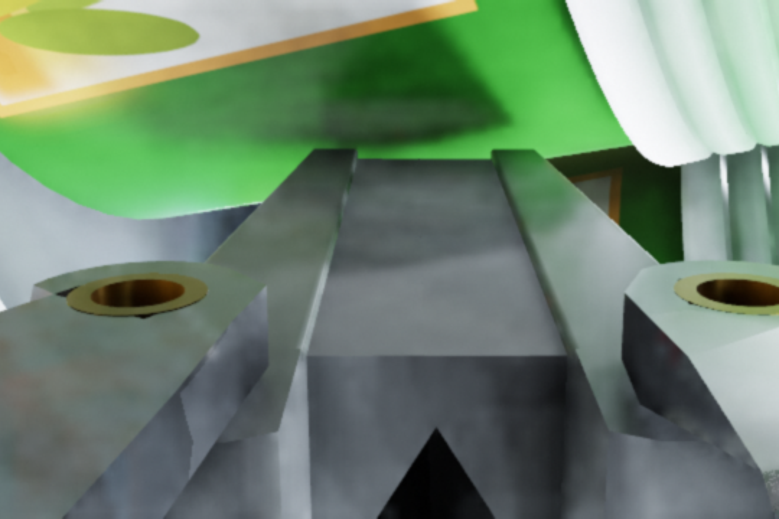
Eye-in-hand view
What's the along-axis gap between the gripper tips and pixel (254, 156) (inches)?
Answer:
0.5 in
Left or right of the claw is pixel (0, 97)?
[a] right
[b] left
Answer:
[b]
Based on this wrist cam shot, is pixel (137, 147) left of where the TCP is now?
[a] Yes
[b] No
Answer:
[a]
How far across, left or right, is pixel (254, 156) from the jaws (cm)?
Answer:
left 1.9 cm
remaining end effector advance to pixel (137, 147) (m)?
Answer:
0.013 m
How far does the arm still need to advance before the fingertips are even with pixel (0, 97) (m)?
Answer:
0.011 m
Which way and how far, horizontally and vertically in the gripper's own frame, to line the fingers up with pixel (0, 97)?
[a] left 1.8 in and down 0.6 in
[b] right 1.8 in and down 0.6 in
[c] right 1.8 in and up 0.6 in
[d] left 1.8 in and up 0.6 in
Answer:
[d]
